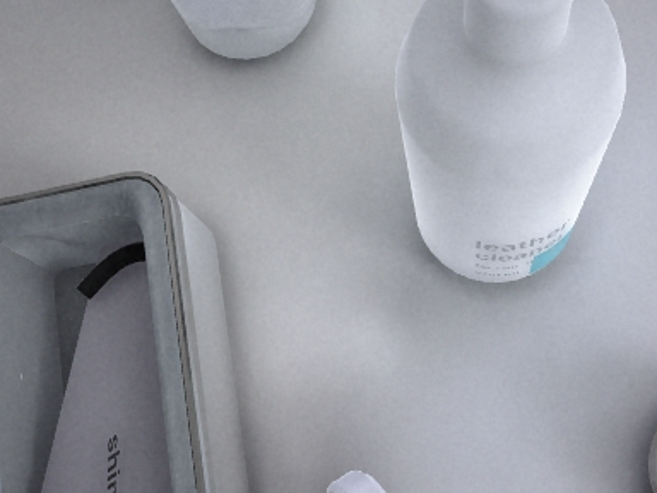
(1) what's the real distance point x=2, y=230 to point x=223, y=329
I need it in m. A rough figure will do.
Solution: 0.09
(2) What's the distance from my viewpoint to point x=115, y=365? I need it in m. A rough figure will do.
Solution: 0.35
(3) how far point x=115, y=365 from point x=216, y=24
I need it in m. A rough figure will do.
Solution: 0.14
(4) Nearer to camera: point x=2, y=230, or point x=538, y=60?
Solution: point x=538, y=60
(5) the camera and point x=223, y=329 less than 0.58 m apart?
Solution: yep
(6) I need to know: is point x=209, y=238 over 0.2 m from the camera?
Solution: yep
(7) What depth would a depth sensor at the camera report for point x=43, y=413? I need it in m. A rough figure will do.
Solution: 0.37
